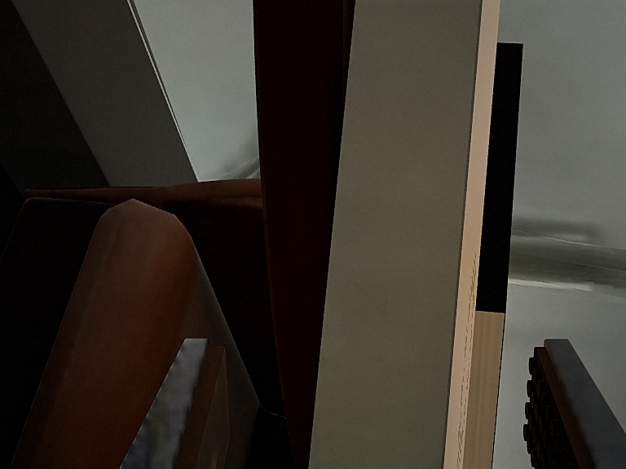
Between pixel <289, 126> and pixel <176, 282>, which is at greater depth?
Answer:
pixel <176, 282>
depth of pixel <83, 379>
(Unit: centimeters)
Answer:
100.5
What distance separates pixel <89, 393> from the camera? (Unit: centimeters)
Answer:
99.8
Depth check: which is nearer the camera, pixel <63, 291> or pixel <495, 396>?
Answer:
pixel <495, 396>
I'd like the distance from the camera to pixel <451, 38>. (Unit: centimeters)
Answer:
18.2
